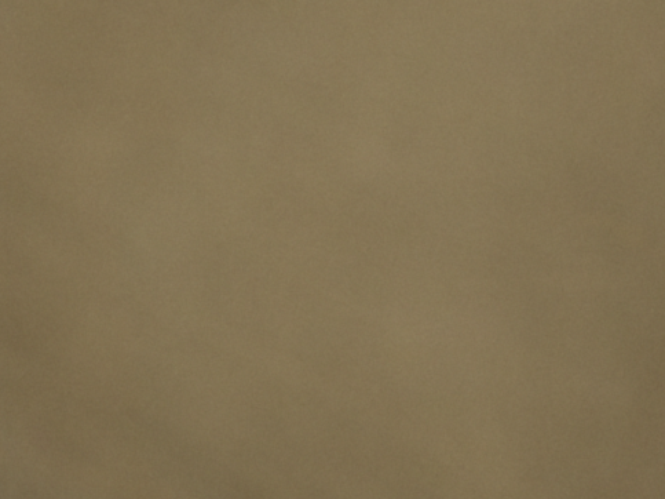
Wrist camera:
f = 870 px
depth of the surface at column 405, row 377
71 mm.
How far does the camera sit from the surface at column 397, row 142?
60 mm.
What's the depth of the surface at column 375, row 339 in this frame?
70 mm.
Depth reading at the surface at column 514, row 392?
66 mm.
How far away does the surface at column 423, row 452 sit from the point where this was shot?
74 mm.
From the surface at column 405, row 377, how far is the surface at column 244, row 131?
23 mm.
